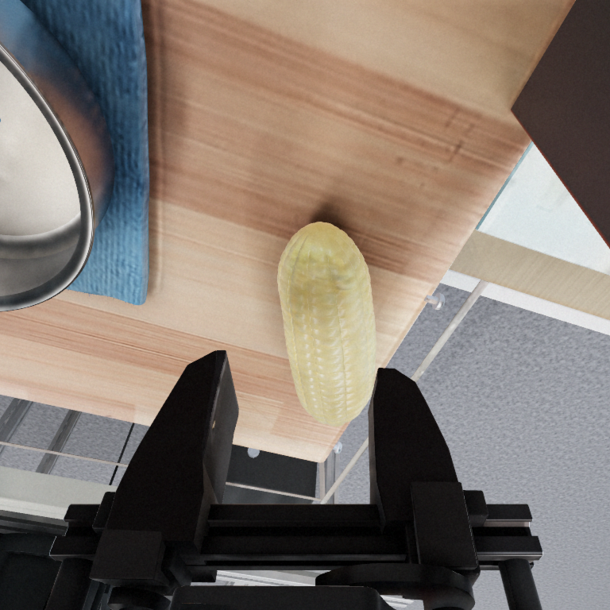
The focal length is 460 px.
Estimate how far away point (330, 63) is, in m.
0.125
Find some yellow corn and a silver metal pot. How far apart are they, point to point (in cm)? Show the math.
Yellow corn: pixel (327, 314), depth ≈ 14.3 cm
Silver metal pot: pixel (40, 169), depth ≈ 14.1 cm
Gap in the image plane ≈ 9.8 cm
Depth gap = 14.3 - 14.1 = 0.2 cm
Total distance = √(gap in the image plane² + depth gap²) = √(9.8² + 0.2²) = 9.8 cm
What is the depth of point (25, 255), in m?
0.159
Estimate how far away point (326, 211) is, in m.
0.155
